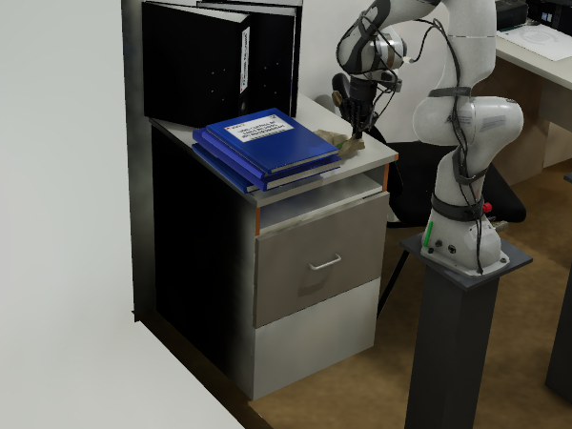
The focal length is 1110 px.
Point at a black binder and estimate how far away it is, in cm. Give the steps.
Location: (182, 80)
Endpoints: (192, 126), (196, 6)
Size in the image = sqrt((196 - 192)**2 + (126 - 6)**2) = 120 px
True size ~ 34.6 cm
Distance from the camera = focal length * true size / size in the image = 1110 * 34.6 / 120 = 320.1 cm
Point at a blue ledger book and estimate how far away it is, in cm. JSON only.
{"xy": [274, 129], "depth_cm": 302.1}
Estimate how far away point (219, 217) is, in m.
3.12
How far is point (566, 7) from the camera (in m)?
3.91
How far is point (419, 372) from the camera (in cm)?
290.8
